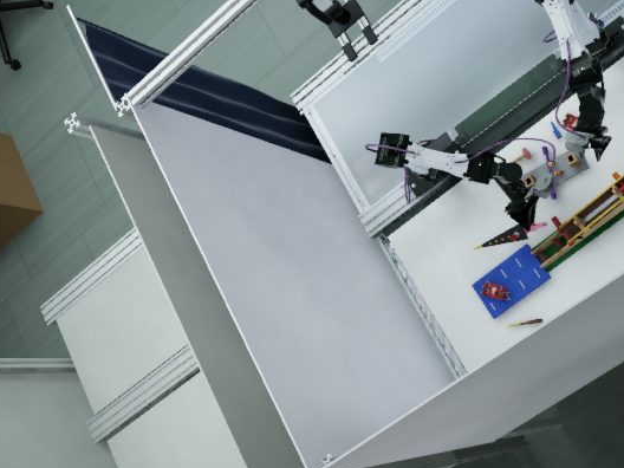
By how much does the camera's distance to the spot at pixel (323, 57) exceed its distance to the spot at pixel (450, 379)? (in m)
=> 1.29 m
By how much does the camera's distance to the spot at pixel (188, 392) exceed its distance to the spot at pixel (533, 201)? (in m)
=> 0.82 m
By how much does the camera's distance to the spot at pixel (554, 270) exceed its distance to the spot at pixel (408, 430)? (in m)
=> 0.74 m
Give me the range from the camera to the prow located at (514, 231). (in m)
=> 2.79 m
